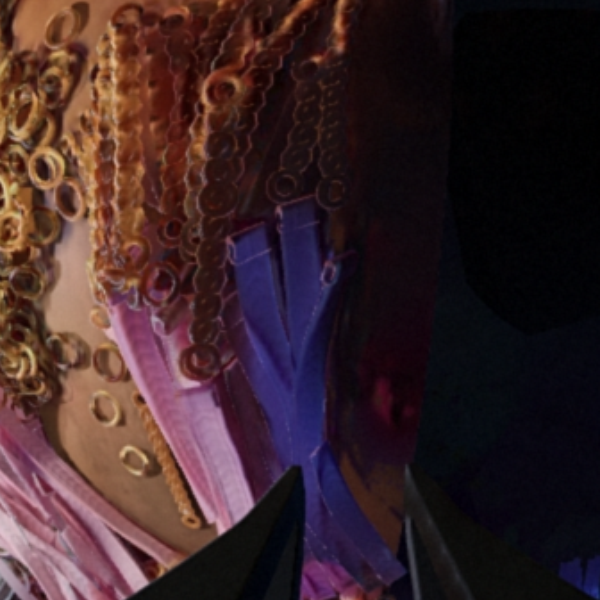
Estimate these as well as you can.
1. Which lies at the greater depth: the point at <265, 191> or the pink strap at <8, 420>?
The pink strap at <8, 420>.
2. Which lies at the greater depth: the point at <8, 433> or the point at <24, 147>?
The point at <8, 433>.
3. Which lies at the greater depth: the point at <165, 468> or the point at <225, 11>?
The point at <165, 468>.
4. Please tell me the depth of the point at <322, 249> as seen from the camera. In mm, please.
Around 201 mm.
